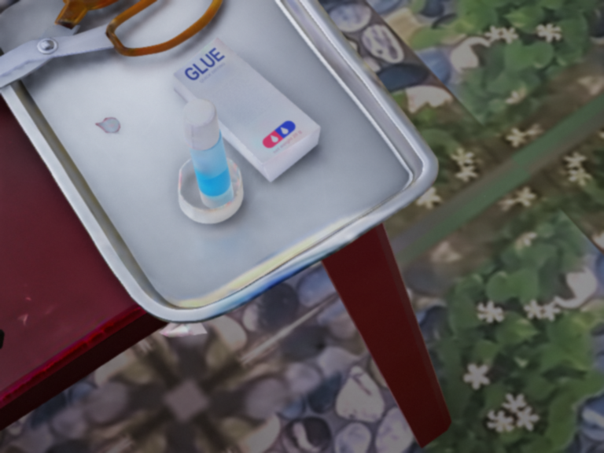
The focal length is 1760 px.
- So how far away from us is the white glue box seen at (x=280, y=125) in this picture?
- 117.4 cm
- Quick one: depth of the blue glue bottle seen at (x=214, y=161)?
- 111.6 cm
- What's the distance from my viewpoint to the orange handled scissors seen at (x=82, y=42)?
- 122.0 cm
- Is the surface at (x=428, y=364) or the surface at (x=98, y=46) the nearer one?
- the surface at (x=98, y=46)
